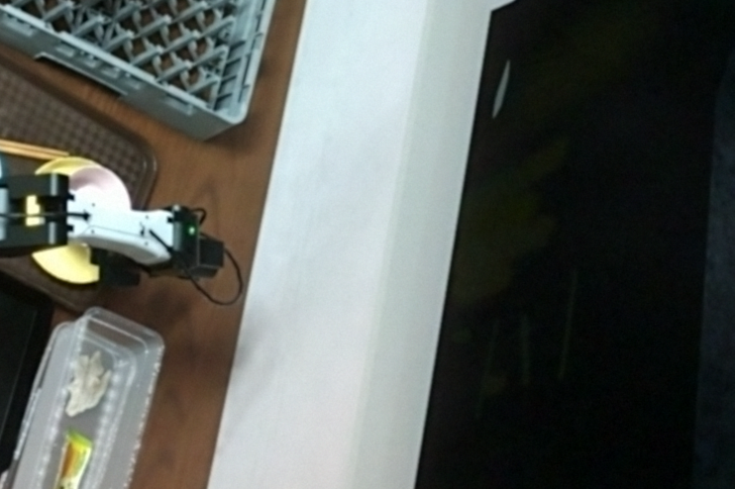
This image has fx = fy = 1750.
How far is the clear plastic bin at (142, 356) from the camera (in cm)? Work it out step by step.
Physical size ≈ 15.5 cm
Edge pixels: (33, 414), (139, 445)
Size in the image = sqrt((139 - 33)^2 + (445 - 414)^2) = 110 px
Depth = focal length * physical size / size in the image = 1750 * 15.5 / 110 = 246.6 cm
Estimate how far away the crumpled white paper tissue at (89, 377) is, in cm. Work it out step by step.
Physical size ≈ 8.8 cm
Edge pixels: (81, 411), (97, 351)
Size in the image = sqrt((97 - 81)^2 + (411 - 351)^2) = 62 px
Depth = focal length * physical size / size in the image = 1750 * 8.8 / 62 = 248.4 cm
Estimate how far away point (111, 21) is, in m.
2.696
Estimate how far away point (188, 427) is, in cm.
261.5
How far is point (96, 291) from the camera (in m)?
2.581
